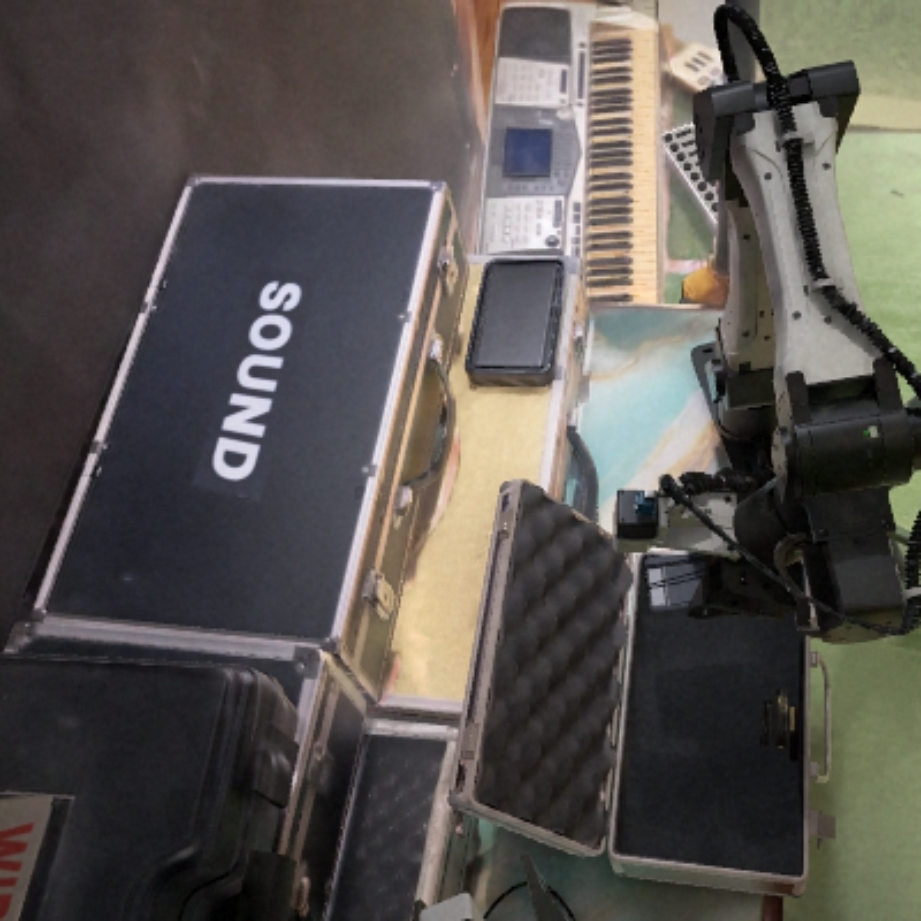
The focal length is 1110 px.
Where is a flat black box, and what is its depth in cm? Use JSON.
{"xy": [539, 295], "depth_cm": 109.5}
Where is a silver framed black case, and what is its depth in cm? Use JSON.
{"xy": [680, 800], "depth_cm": 92.2}
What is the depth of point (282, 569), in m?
0.872
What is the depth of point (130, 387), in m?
0.981
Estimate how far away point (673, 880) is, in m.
0.890
